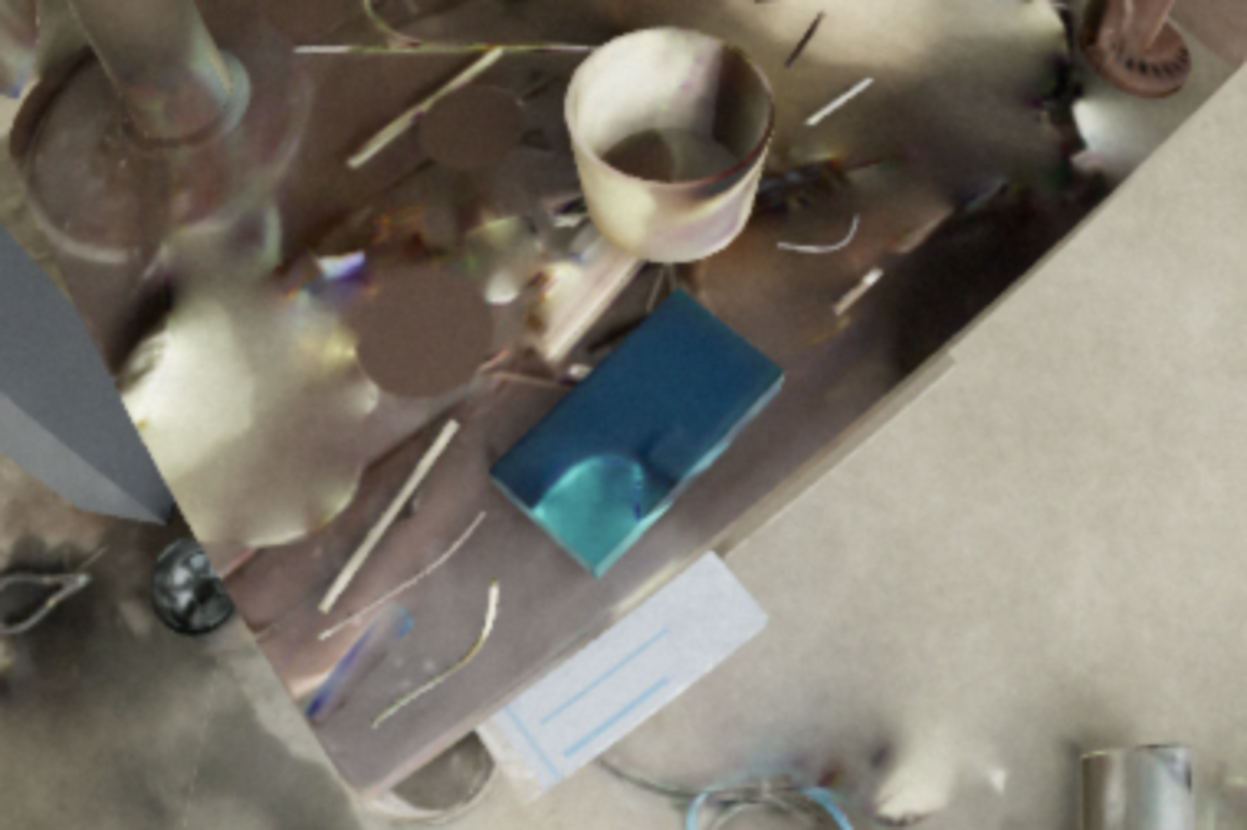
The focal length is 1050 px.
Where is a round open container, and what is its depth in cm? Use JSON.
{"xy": [703, 142], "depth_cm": 60.9}
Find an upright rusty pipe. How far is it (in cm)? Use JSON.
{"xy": [1127, 34], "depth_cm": 59.3}
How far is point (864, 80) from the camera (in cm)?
62.0
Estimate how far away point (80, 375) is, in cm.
105.0
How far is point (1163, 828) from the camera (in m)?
0.884
